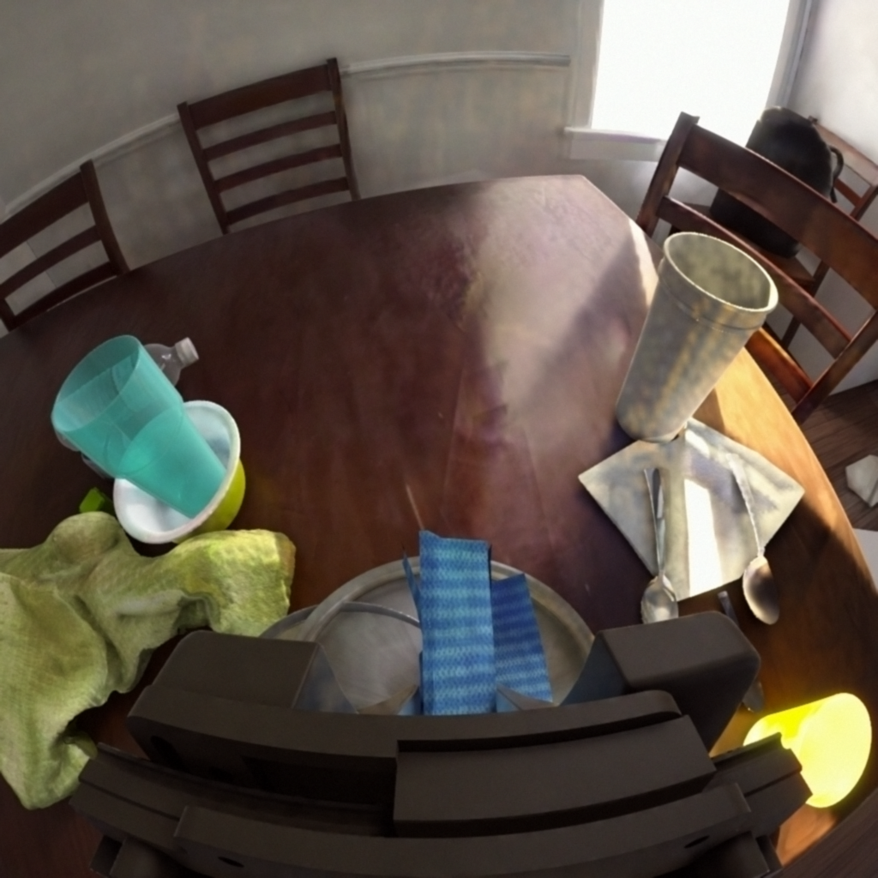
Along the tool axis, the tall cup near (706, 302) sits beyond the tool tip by fourteen centimetres.
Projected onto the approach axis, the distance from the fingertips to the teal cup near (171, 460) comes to sixteen centimetres.
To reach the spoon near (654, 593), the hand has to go right.
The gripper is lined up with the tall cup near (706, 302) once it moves sixteen centimetres right and fourteen centimetres up.
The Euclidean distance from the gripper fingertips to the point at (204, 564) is twenty-one centimetres.
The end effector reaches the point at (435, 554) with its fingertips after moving one centimetre left, five centimetres up and two centimetres forward.
